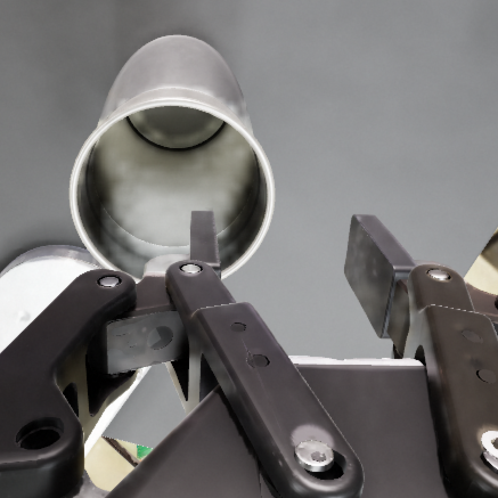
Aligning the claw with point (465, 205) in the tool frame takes 21.7 cm right and 9.8 cm down.
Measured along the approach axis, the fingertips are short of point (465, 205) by 27.5 cm.
